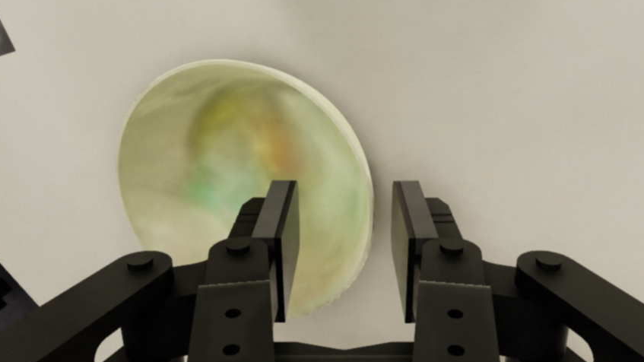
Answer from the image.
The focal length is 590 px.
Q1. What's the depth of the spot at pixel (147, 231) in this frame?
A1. 19.5 centimeters

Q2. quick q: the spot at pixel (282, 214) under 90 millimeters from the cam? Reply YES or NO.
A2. NO

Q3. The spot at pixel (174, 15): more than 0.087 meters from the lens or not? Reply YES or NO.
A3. YES

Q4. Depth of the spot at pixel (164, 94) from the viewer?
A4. 17.9 centimeters

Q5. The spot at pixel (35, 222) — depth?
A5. 25.7 centimeters

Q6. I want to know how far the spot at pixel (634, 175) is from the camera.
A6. 17.4 centimeters

